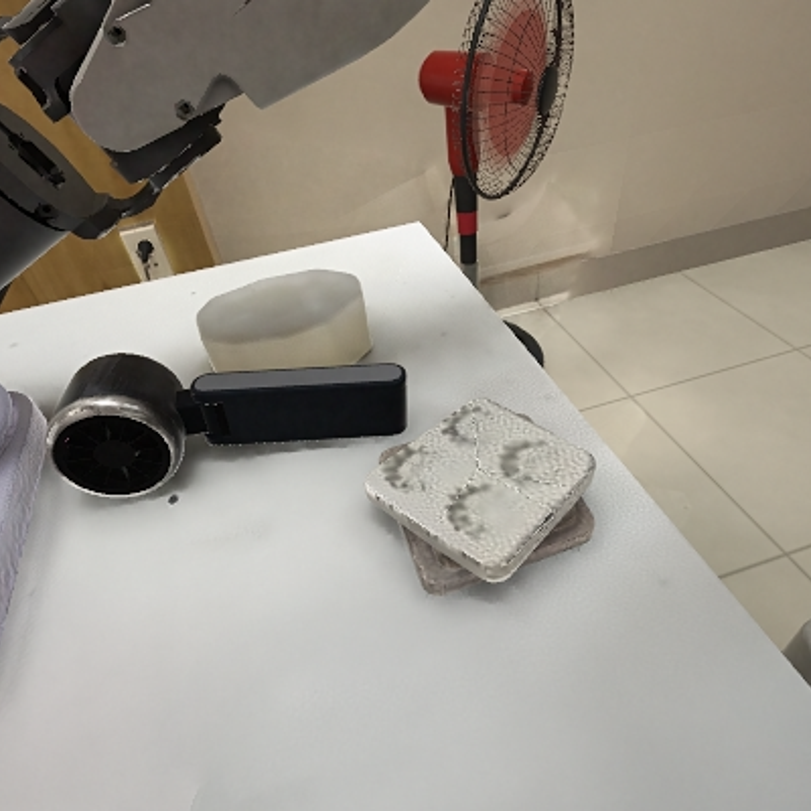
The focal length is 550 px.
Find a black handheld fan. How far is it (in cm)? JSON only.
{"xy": [88, 434], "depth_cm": 25.6}
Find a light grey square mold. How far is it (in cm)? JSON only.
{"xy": [459, 475], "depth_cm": 24.2}
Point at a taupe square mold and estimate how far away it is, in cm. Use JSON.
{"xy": [432, 566], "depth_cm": 22.6}
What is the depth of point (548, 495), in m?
0.228
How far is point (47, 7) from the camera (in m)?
0.203
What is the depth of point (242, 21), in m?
0.195
